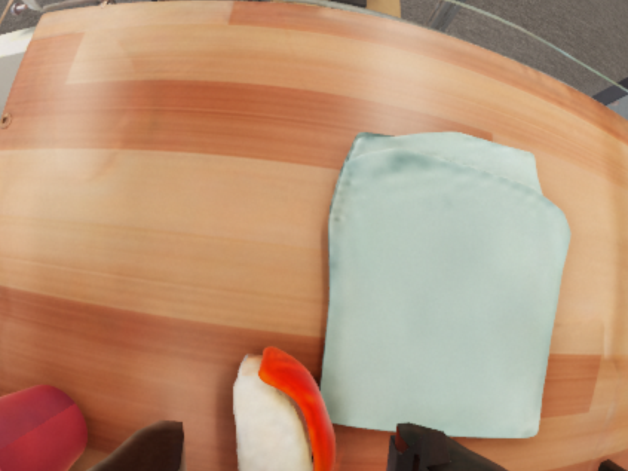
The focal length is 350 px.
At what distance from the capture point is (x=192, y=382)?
10.9 cm

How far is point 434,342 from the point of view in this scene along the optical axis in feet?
0.378

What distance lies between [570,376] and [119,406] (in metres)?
0.196

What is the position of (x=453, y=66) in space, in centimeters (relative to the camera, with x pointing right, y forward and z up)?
(6.2, 13.7, 7.5)

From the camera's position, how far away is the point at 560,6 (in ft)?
2.802

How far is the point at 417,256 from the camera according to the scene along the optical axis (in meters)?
0.118

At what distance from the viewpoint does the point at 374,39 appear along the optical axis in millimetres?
133

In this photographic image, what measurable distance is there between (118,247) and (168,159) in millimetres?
36

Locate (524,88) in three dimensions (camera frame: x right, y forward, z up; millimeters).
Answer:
(102, 141, 72)

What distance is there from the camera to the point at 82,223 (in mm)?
111

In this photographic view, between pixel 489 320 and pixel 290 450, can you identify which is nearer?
pixel 290 450

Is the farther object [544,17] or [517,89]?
[544,17]

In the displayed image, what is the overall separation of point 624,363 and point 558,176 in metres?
0.110

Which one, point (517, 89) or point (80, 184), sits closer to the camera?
point (80, 184)

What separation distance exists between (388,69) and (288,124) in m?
0.049

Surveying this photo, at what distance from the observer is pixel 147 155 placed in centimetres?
11.7

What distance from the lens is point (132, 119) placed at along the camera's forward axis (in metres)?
0.118

